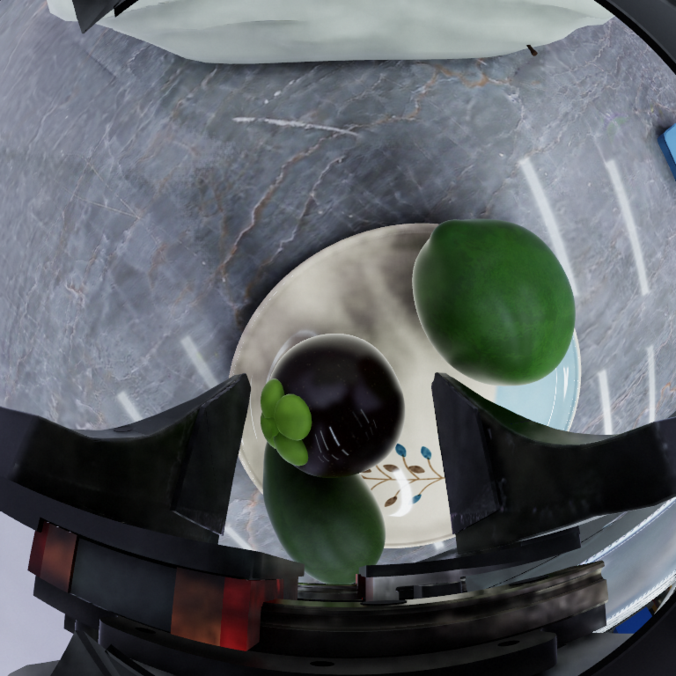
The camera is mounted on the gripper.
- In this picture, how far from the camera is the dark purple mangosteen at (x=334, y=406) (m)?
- approx. 0.117 m
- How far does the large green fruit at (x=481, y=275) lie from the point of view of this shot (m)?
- approx. 0.101 m
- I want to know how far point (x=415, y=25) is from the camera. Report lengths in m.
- approx. 0.090 m
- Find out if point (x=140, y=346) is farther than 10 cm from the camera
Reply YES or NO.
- YES
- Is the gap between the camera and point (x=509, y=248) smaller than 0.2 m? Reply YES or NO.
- YES
